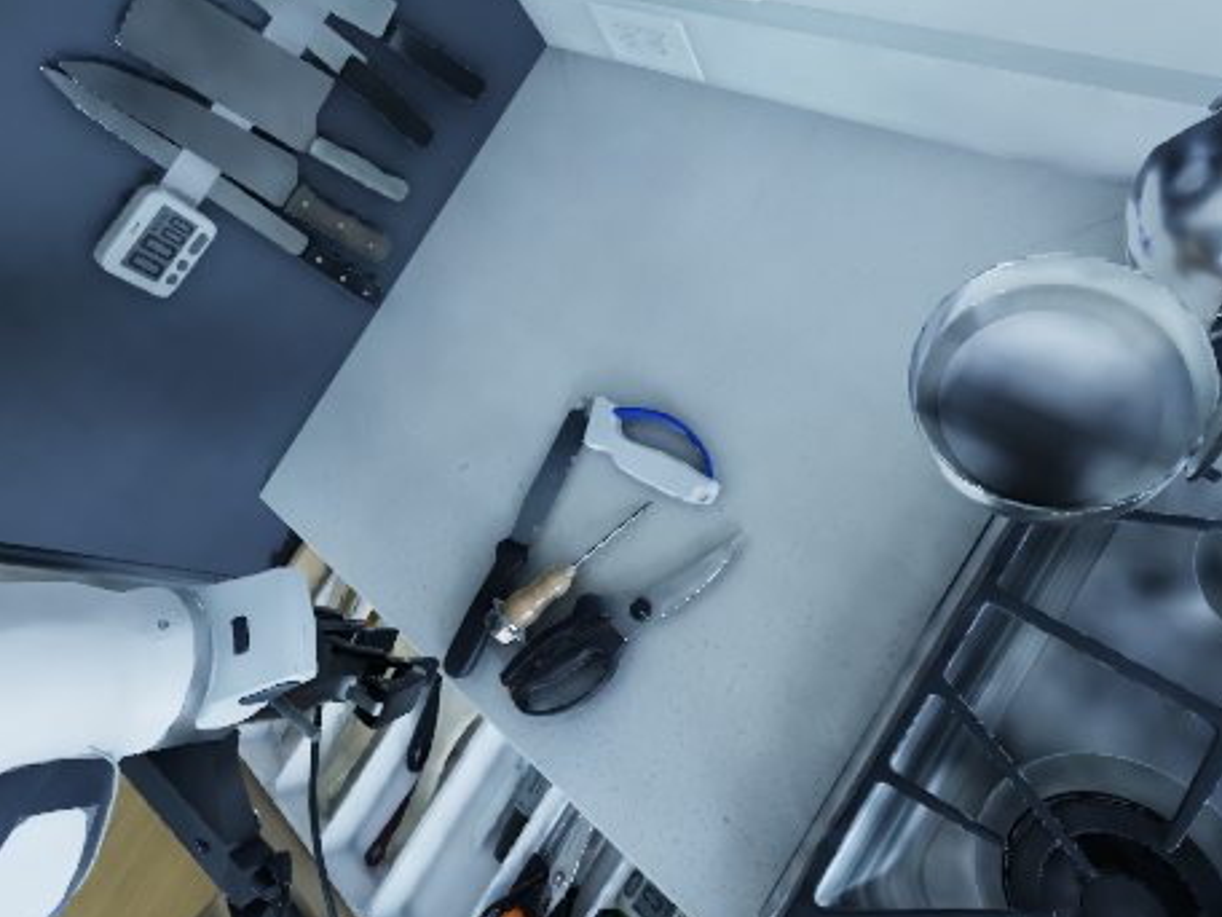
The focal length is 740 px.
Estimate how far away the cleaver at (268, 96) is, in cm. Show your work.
Real span: about 7.1 cm
Edges: (252, 123), (294, 54)
Span in the image = sqrt((294 - 252)^2 + (123 - 54)^2) = 81 px
Distance = focal length * real span / span in the image = 740 * 7.1 / 81 = 64.9 cm
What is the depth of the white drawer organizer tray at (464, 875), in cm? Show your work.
Real span: about 11.0 cm
Edges: (423, 820), (516, 877)
Span in the image = sqrt((516 - 423)^2 + (877 - 820)^2) = 109 px
Distance = focal length * real span / span in the image = 740 * 11.0 / 109 = 74.7 cm
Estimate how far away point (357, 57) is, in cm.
69.7
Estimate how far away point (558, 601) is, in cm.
65.0
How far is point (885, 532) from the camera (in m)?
0.55
